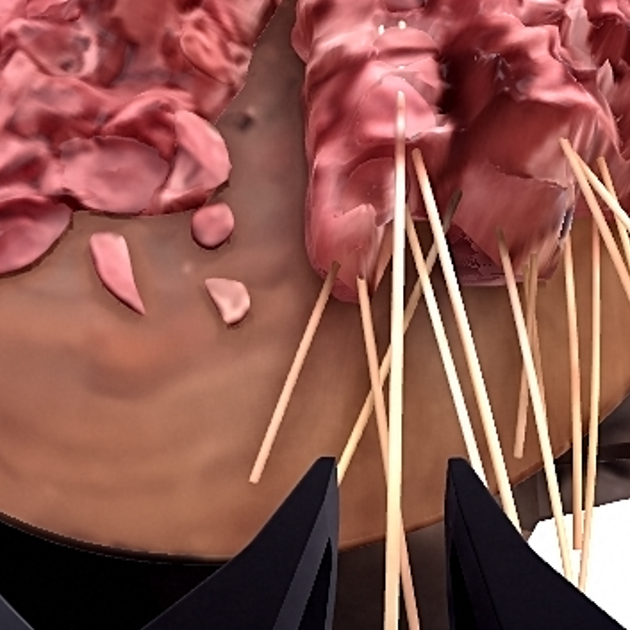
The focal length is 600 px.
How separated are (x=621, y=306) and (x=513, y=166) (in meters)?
0.084

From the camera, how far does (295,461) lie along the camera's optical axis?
0.186 meters

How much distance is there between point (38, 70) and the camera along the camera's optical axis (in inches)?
7.29

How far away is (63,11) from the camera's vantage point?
7.46 inches

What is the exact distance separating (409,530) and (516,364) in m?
0.070

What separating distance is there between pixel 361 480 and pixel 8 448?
115 mm

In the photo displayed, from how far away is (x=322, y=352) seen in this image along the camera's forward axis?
0.647 feet

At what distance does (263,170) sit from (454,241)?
0.075m

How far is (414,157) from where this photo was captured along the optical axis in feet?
0.546

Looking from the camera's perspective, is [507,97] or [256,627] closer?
[256,627]

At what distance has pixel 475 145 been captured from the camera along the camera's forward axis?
171mm

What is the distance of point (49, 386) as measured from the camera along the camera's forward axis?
182 millimetres

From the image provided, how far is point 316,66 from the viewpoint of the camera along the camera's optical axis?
0.649 feet

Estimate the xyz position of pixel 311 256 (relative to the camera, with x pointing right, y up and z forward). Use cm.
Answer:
(-0.1, 2.0, 20.6)

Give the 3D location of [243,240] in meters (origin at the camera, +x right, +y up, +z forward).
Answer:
(-0.025, 0.025, 0.205)

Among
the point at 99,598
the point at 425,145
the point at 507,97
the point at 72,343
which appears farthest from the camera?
the point at 99,598

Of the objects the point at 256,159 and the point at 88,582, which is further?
the point at 88,582
